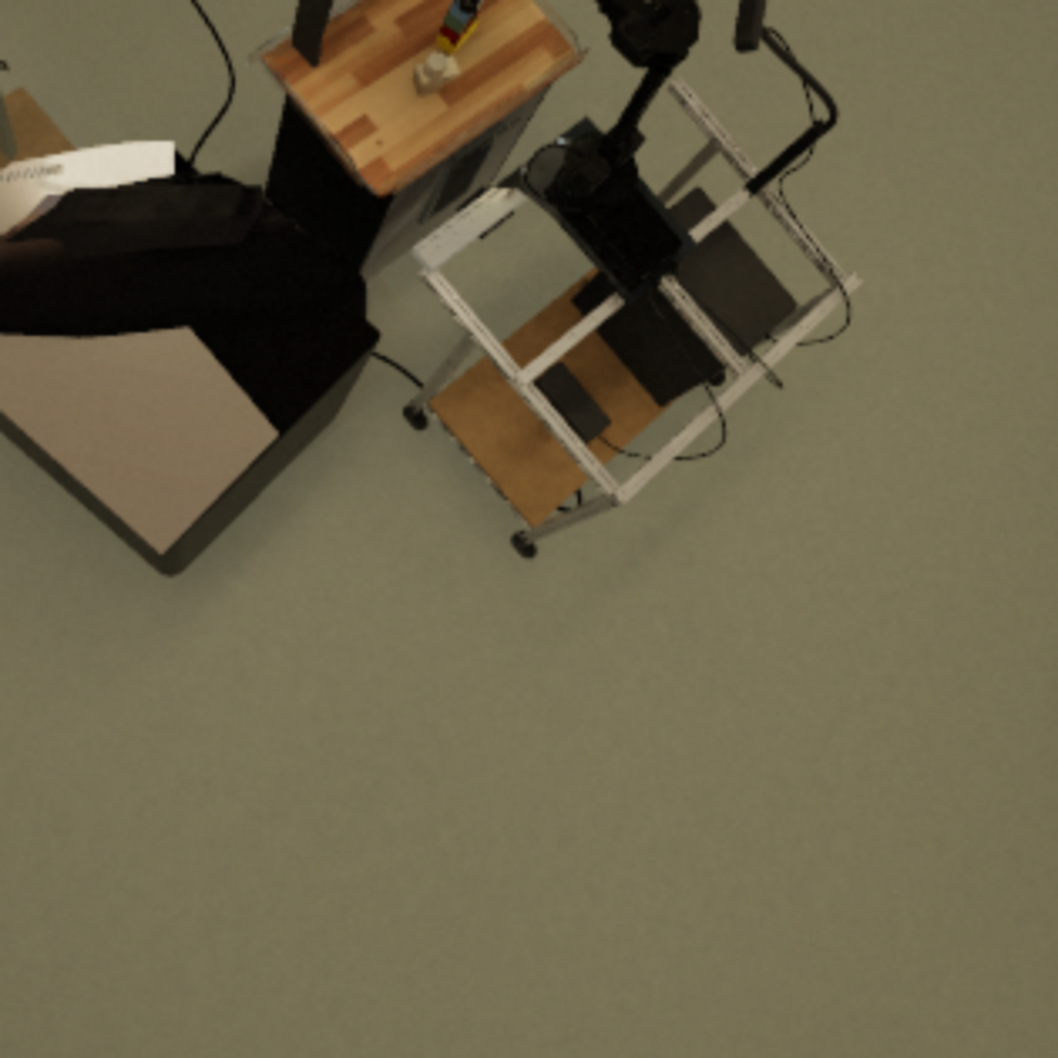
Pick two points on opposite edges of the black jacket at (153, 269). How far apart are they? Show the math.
Actual size ≈ 19.9 cm
Opposite edges: (147, 178), (158, 328)
Size in the image = √((158 − 147)² + (328 − 178)²) = 150 px
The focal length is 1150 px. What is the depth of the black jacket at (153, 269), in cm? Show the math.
Depth = focal length × actual size ÷ size in the image = 1150 × 19.9 ÷ 150 = 152.6 cm
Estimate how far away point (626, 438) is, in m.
2.007
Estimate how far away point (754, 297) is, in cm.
179.7
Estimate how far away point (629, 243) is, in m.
1.578
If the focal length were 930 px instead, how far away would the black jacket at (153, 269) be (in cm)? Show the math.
Depth = focal length × actual size ÷ size in the image = 930 × 19.9 ÷ 150 = 123.4 cm
